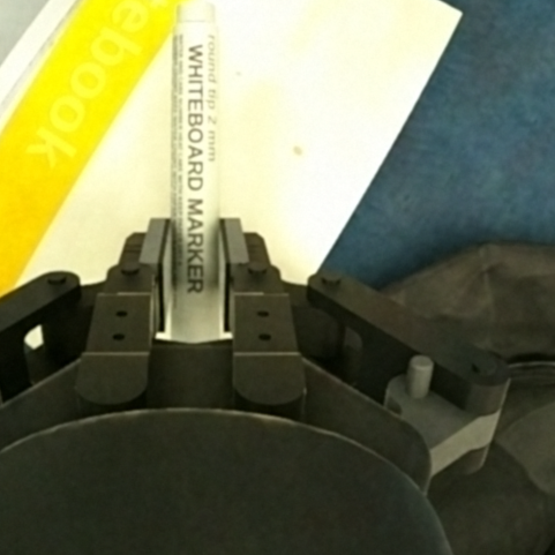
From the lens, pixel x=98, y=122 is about 24.1cm away.
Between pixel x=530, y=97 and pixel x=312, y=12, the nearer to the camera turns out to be pixel x=312, y=12.
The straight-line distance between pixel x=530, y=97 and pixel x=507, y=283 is 9.8cm.
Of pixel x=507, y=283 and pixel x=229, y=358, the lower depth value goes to pixel x=229, y=358.
